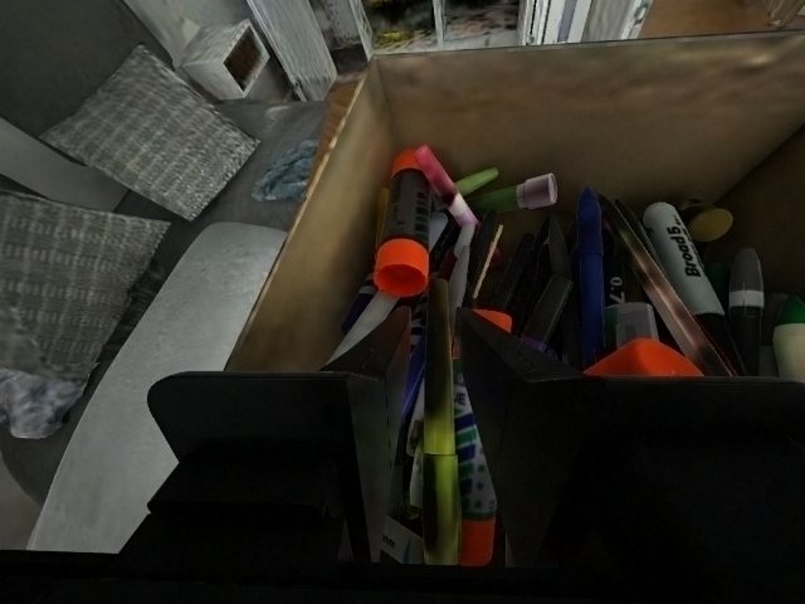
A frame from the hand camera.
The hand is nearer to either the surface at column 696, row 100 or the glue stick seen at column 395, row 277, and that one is the glue stick seen at column 395, row 277.
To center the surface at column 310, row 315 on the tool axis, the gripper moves 5.7 centimeters to the left and 1.1 centimeters down.
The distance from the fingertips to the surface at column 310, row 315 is 6.2 centimeters.
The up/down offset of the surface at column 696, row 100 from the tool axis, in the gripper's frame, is 8.0 centimeters up.
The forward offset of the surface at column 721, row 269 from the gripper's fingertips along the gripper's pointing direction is 2.5 centimeters.
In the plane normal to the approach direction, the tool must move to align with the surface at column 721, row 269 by 12.7 centimeters to the right and 1.3 centimeters up.
